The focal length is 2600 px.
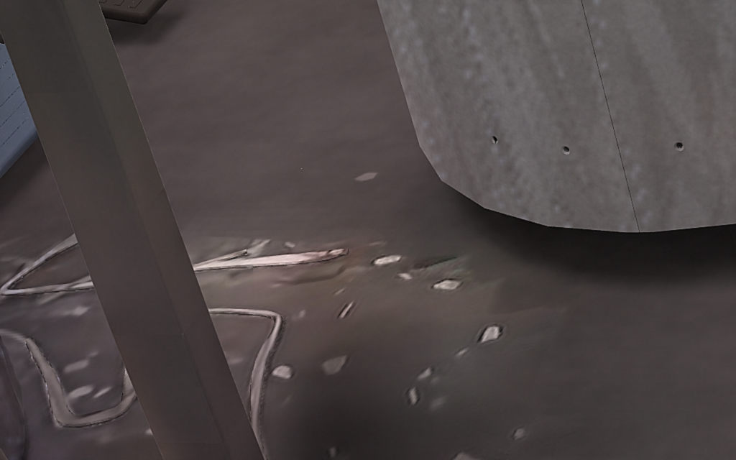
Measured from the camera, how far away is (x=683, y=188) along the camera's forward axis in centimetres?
178.3

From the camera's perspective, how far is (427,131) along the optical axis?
193.2 cm

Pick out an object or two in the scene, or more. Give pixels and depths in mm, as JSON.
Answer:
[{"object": "long thin strip", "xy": [261, 357], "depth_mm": 1904}, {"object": "grey strip", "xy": [57, 407], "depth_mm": 1921}]

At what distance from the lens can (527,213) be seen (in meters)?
1.862

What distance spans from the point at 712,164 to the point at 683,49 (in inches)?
3.53

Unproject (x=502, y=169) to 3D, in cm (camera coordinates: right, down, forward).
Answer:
(9.6, -4.3, 185.7)

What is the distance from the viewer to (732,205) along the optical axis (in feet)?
5.843

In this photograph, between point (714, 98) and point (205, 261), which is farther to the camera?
point (205, 261)

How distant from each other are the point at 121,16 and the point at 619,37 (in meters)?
0.802

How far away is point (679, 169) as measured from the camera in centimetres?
177.5

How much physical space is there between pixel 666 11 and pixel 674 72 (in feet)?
0.153

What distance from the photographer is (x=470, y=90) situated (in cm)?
183.4

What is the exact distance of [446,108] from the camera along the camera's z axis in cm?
187.5

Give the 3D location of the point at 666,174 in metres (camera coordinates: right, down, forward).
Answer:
(0.205, -0.038, 1.780)

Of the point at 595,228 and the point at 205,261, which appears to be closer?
the point at 595,228

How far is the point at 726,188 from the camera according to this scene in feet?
5.822
